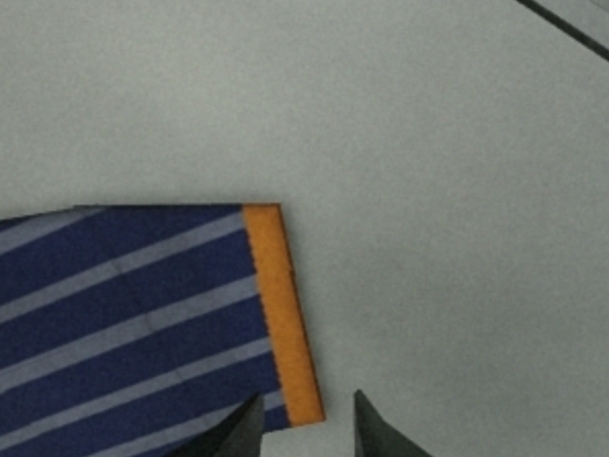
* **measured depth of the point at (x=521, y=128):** 14.2 centimeters
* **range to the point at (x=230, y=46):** 14.7 centimeters
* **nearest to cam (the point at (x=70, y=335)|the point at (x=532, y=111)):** the point at (x=532, y=111)
